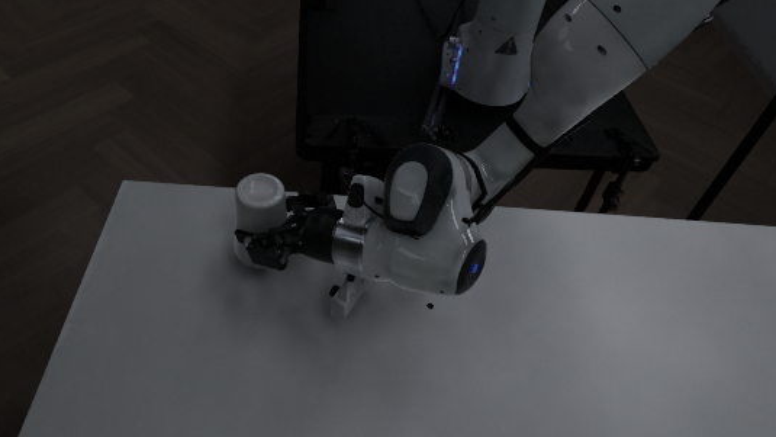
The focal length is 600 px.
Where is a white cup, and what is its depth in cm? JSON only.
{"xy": [264, 196], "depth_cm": 82.9}
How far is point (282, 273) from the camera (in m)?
0.913
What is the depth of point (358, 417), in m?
0.767
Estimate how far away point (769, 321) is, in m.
0.912
